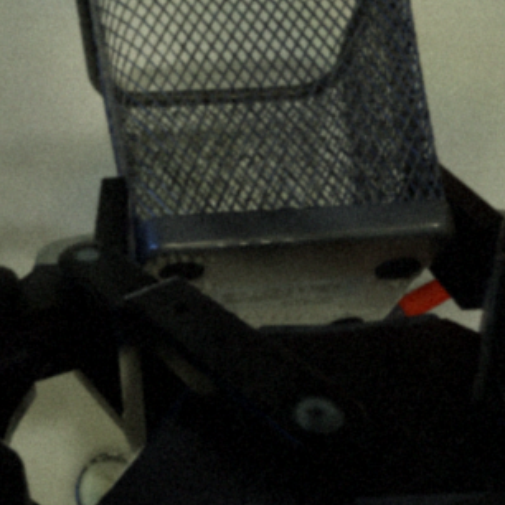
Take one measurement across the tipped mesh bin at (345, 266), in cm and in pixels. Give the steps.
Actual size ≈ 7.7 cm
Edges: (104, 108), (420, 66)
Size in the image = √((420 − 104)² + (108 − 66)²) = 319 px
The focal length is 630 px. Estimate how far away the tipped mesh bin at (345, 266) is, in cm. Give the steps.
Distance from the camera = focal length × actual size ÷ size in the image = 630 × 7.7 ÷ 319 = 15.2 cm
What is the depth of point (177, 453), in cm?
7.7
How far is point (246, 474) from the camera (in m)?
0.07
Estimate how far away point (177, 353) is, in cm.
8.5
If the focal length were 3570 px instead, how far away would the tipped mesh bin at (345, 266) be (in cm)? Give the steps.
Distance from the camera = focal length × actual size ÷ size in the image = 3570 × 7.7 ÷ 319 = 86.2 cm
